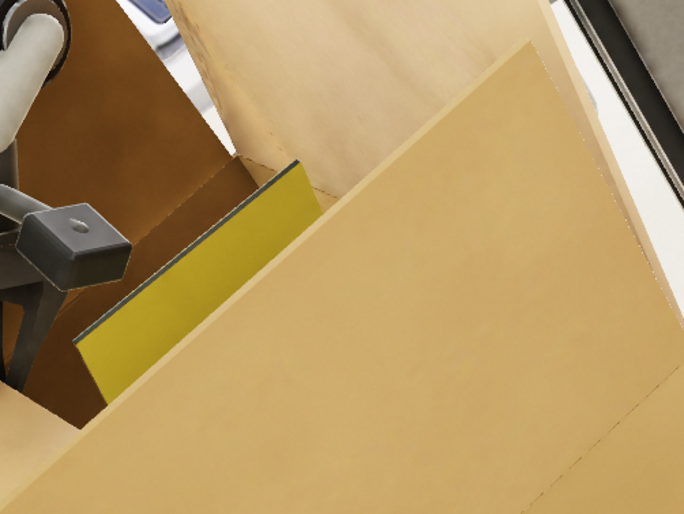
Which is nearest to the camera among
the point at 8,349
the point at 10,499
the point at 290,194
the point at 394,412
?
the point at 10,499

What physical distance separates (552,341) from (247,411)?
0.514 feet

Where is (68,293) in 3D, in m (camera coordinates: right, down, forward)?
(-0.146, 0.020, 2.048)

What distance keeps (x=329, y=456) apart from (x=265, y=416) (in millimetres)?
42

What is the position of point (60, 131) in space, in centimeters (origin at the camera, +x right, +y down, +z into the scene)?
(-15.0, -6.7, 203.5)

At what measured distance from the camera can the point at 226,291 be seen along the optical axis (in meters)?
1.881

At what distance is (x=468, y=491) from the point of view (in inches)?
65.10

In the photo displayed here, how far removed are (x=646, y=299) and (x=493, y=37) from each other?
0.439ft

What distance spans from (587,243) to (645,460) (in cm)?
11.7

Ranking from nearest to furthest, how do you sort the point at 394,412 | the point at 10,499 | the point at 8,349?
the point at 10,499, the point at 394,412, the point at 8,349

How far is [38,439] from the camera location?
1896 mm

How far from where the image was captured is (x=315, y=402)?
5.206 feet

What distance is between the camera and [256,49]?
6.415 ft

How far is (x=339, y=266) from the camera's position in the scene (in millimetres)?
1569

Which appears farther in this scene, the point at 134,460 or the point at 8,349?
the point at 8,349

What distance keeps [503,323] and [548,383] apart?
43mm

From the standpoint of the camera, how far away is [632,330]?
5.498 ft

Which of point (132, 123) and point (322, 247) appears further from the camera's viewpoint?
point (132, 123)

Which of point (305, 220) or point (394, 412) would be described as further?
point (305, 220)

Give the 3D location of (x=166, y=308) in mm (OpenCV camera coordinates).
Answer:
(-85, 25, 1859)

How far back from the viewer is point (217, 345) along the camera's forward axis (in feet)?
5.075

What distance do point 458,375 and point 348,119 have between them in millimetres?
302

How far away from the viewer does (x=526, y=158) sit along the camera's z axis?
1.606 meters
